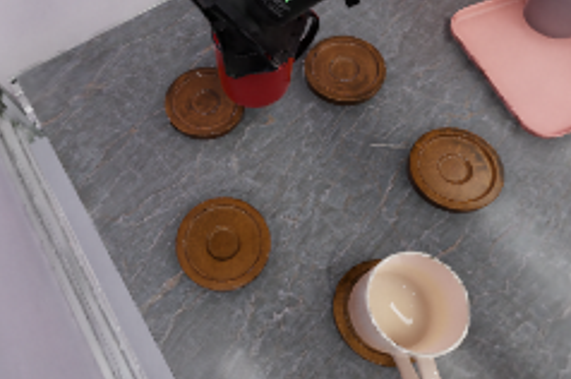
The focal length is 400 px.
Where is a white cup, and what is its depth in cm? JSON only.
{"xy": [411, 322], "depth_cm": 41.9}
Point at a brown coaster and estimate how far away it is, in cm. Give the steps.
Location: (341, 75)
Opposite edges: (302, 70), (385, 70)
Apparent size = 385 − 302 = 83 px
Physical size ≈ 11.0 cm
Distance from the camera = focal length × physical size ÷ apparent size = 400 × 11.0 ÷ 83 = 53.0 cm
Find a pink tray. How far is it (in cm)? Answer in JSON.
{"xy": [507, 58], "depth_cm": 55.0}
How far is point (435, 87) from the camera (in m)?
0.543
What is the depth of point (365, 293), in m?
0.353
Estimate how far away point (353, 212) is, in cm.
48.3
